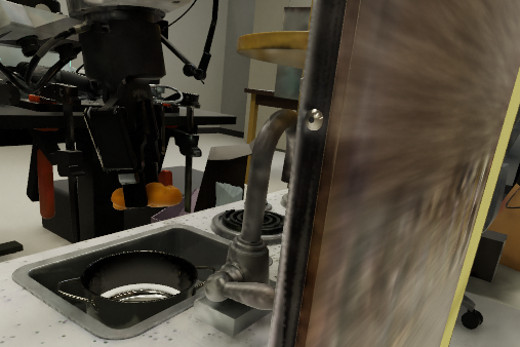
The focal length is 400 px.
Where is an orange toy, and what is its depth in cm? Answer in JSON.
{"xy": [157, 199], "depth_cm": 41.5}
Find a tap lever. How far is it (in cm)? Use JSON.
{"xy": [213, 283], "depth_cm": 34.8}
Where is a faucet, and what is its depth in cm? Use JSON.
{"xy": [252, 199], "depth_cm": 36.4}
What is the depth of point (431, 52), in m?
0.233
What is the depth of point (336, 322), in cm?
22.4
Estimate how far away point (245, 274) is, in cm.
37.2
